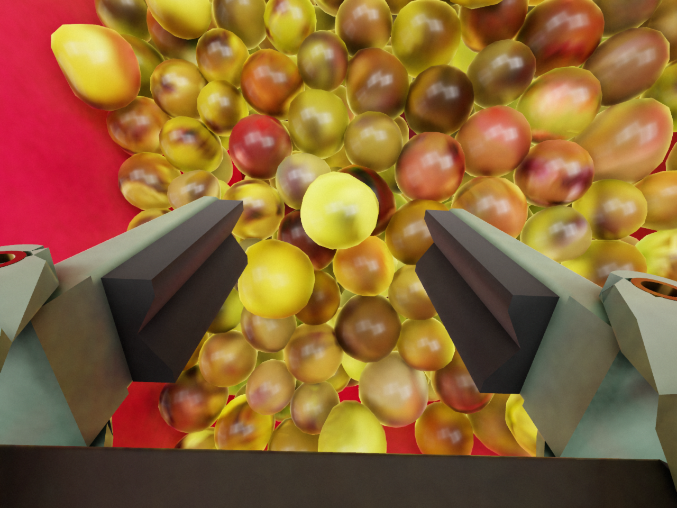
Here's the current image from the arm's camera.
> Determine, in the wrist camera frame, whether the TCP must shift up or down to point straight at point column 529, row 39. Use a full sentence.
In the wrist camera image, pointing straight at point column 529, row 39 requires the gripper to move up.
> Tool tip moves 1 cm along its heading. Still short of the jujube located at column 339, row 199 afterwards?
Yes.
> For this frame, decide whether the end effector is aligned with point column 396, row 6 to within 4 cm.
No.
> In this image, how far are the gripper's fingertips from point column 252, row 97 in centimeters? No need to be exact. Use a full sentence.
Measured from the fingertips, point column 252, row 97 is 11 cm away.
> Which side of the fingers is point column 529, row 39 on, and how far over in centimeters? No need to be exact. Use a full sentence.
Centering the tool tip on point column 529, row 39 calls for a sideways translation of 10 cm to the right.
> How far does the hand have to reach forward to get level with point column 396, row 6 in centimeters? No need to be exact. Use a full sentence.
The forward distance from the fingertips along the gripper's pointing direction to point column 396, row 6 is 10 cm.
